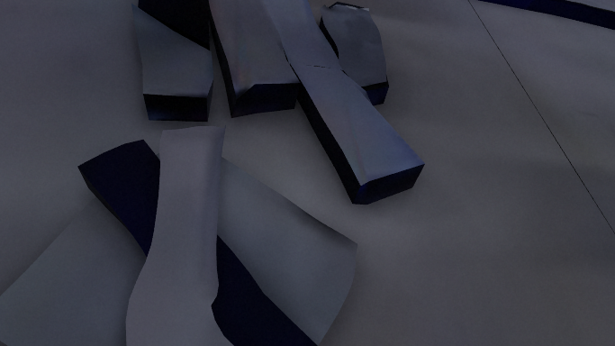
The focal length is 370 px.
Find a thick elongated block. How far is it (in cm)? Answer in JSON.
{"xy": [357, 146], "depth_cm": 29.0}
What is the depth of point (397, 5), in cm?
52.7
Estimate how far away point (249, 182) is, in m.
0.24
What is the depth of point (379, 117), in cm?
31.4
